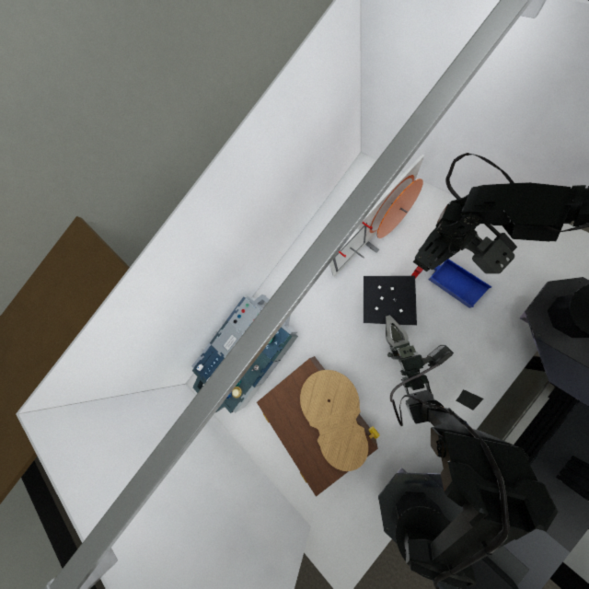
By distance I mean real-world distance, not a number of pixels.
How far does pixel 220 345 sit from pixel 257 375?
165 millimetres

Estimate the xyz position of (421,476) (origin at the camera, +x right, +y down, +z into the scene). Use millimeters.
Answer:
(304, 436, 550)

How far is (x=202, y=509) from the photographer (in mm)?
516

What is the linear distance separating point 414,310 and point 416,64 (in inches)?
22.66

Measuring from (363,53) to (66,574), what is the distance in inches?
43.36

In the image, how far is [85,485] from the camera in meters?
0.416

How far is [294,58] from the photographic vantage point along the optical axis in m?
0.443

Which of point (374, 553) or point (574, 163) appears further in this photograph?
point (374, 553)

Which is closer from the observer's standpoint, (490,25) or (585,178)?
(490,25)

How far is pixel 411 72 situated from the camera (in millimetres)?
534

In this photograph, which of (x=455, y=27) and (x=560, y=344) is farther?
(x=560, y=344)

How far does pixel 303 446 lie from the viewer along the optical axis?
2.100 feet

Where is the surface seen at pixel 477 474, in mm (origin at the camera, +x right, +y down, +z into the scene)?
(217, 214, 272)

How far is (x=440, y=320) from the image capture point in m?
0.698

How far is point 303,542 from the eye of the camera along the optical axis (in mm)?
616

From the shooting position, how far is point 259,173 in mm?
545

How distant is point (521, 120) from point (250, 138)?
1.850ft
